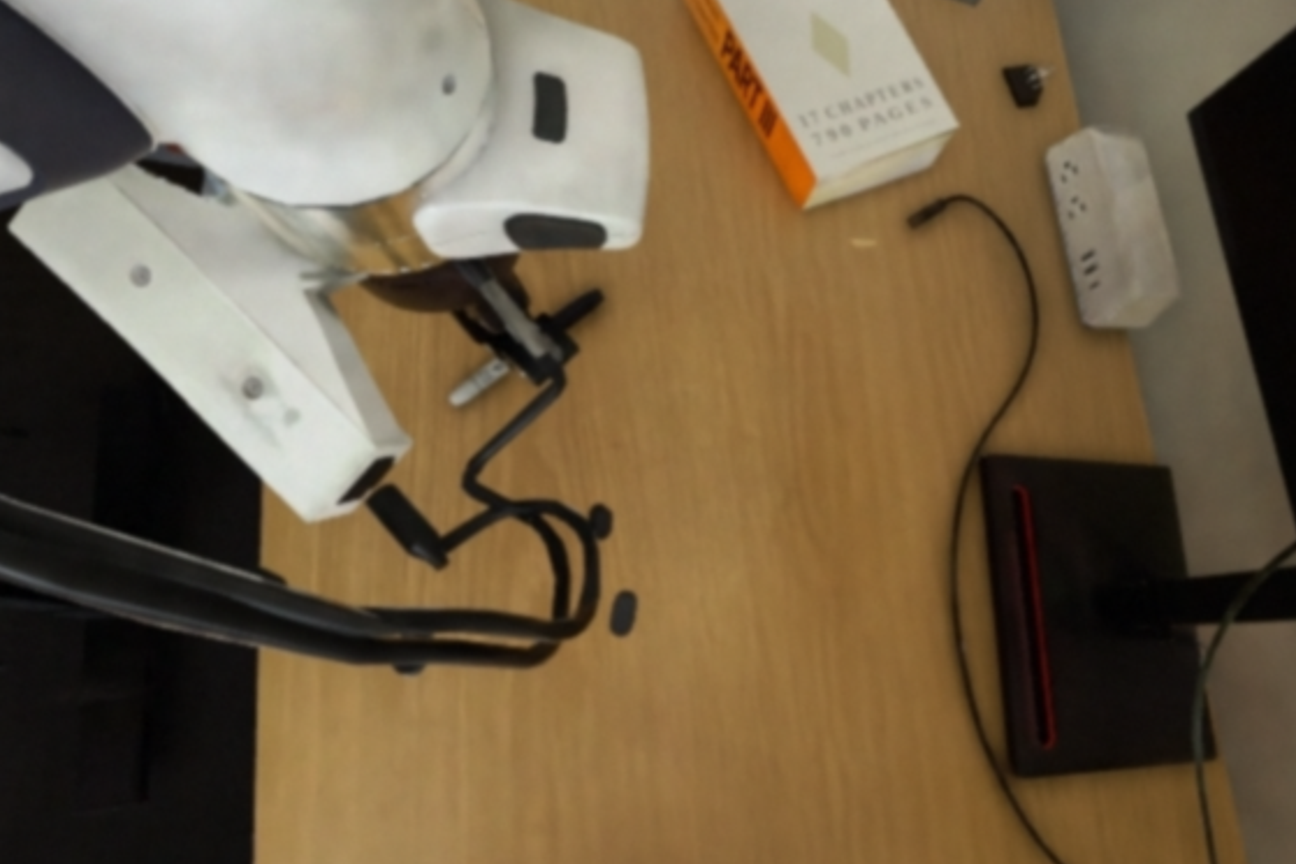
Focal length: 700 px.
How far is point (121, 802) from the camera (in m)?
0.96
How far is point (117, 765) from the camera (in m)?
0.97
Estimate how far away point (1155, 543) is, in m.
0.63
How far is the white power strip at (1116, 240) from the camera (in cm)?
66.0
